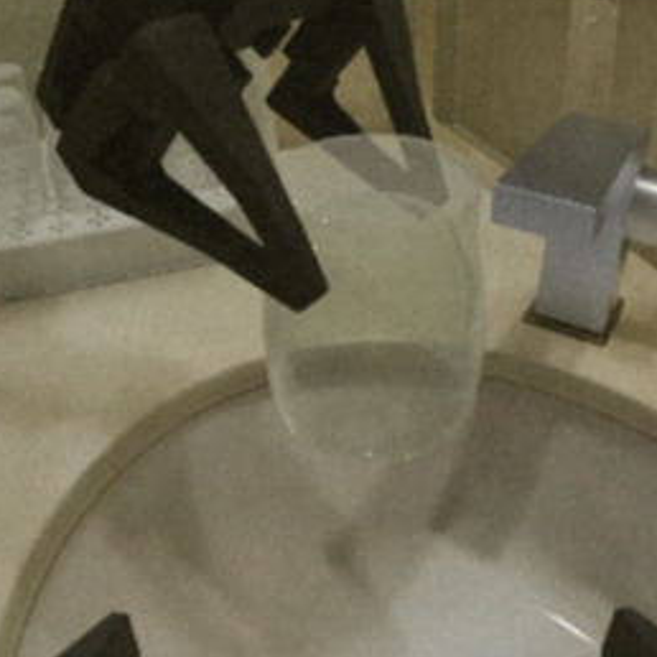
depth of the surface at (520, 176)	0.26 m
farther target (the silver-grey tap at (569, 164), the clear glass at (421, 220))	The silver-grey tap
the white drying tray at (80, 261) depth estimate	0.43 m
